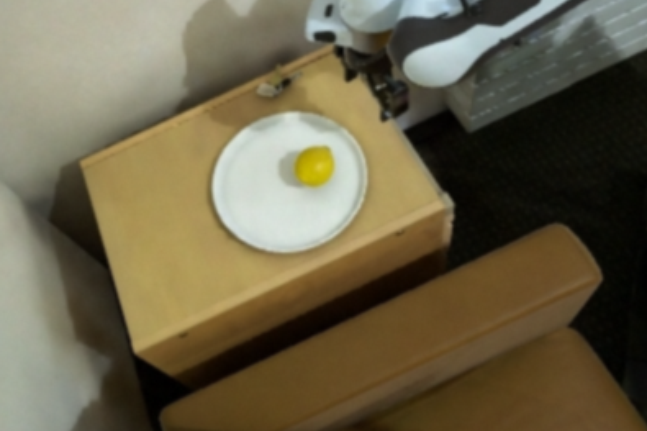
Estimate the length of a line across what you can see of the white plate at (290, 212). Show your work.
Physical size ~ 26.2 cm
Edge pixels: (212, 181), (366, 181)
Apparent size = 366 - 212 = 154 px
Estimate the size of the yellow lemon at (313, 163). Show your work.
Physical size ~ 6.7 cm
Edge pixels: (313, 145), (313, 186)
Apparent size = 186 - 145 = 41 px
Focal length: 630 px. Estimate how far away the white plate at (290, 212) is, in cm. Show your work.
Distance = focal length * physical size / apparent size = 630 * 26.2 / 154 = 107.2 cm
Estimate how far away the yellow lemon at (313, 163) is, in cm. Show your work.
Distance = focal length * physical size / apparent size = 630 * 6.7 / 41 = 103.0 cm
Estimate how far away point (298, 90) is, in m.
1.173
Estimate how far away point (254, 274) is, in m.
1.010
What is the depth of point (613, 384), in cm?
106.9
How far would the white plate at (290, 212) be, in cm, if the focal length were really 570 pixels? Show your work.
Distance = focal length * physical size / apparent size = 570 * 26.2 / 154 = 97.0 cm
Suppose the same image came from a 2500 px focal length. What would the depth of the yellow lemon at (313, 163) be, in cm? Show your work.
Distance = focal length * physical size / apparent size = 2500 * 6.7 / 41 = 408.5 cm
